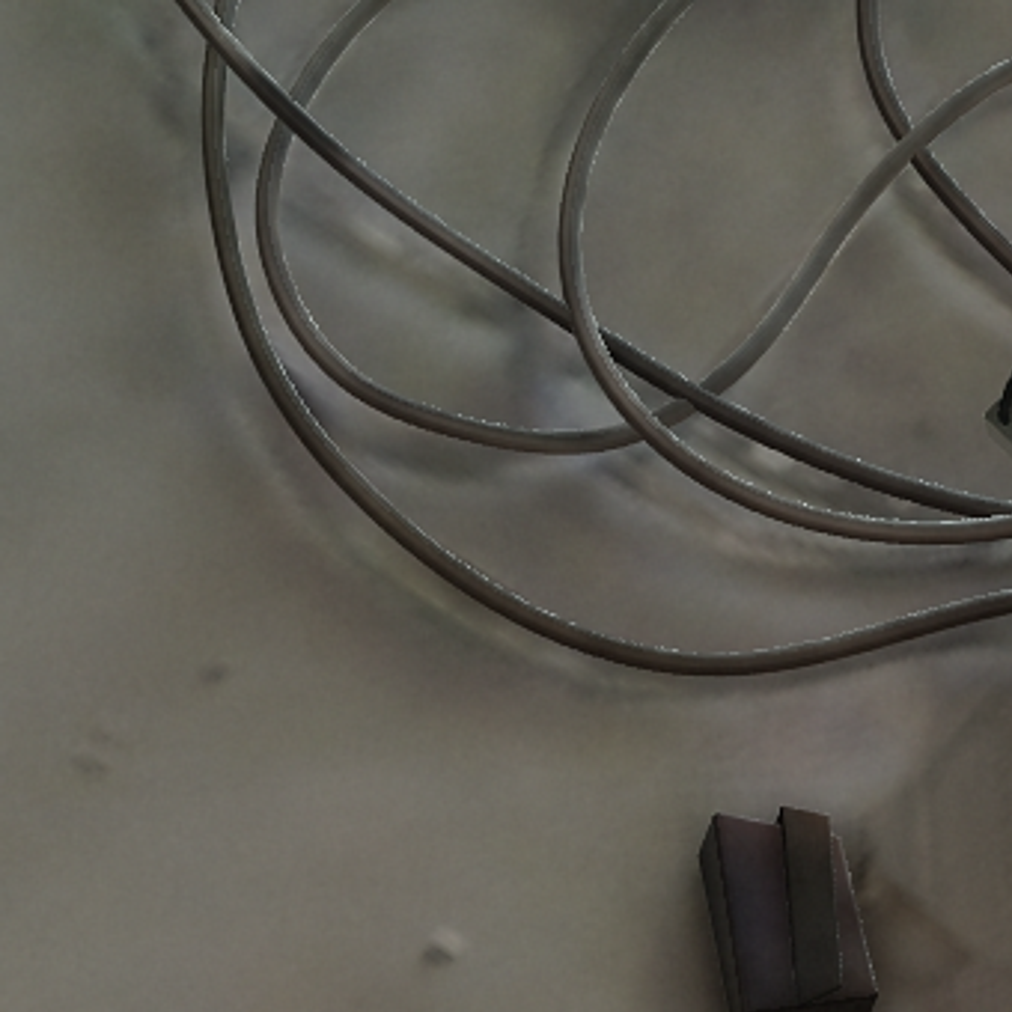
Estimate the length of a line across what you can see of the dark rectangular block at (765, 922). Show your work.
True span ≈ 5.1 cm
Endpoints: (711, 933), (856, 904)
Apparent span = √((856 - 711)² + (933 - 904)²) = 148 px
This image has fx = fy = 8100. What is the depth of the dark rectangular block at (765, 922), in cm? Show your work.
Distance = focal length × true span / apparent span = 8100 × 5.1 / 148 = 279.1 cm
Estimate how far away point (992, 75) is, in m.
2.982
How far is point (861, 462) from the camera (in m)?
2.887
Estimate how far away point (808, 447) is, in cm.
288.6
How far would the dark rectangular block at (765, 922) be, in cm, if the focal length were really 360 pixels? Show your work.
Distance = focal length × true span / apparent span = 360 × 5.1 / 148 = 12.4 cm
